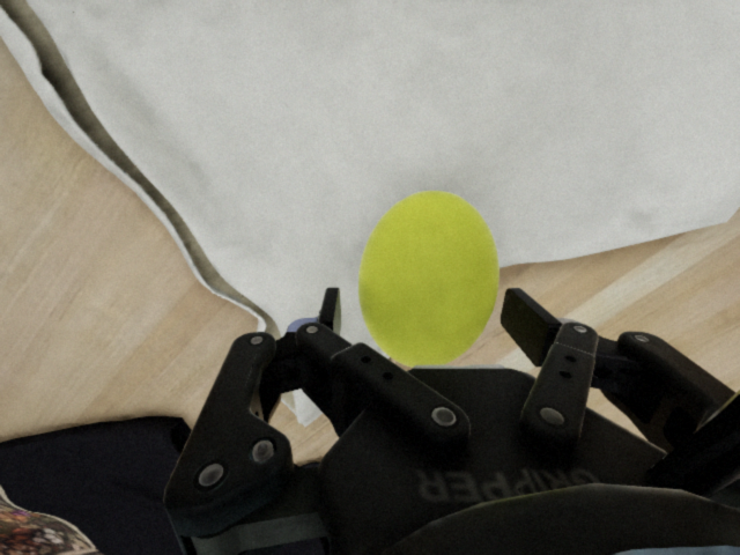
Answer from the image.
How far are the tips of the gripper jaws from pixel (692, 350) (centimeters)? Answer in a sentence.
Measured at the fingertips, my distance to pixel (692, 350) is 25 centimeters.
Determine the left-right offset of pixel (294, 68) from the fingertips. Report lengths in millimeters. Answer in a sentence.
Laterally, pixel (294, 68) lies away from the gripper tips by 65 millimeters to the left.
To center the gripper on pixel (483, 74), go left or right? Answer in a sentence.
With the gripper as reference, pixel (483, 74) sits to the right.
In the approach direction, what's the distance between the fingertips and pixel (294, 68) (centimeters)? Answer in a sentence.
Looking down the gripper's axis, the fingertips are behind pixel (294, 68) by 4 centimeters.
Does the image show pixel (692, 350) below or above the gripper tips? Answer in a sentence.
In the image, pixel (692, 350) is below the gripper tips.
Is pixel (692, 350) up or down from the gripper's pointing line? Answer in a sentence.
For pointing at pixel (692, 350), the required vertical shift in the tool frame is down.
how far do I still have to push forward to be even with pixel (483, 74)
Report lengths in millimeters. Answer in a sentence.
Pixel (483, 74) lies ahead of the gripper tips, along the gripper axis, by 16 millimeters.
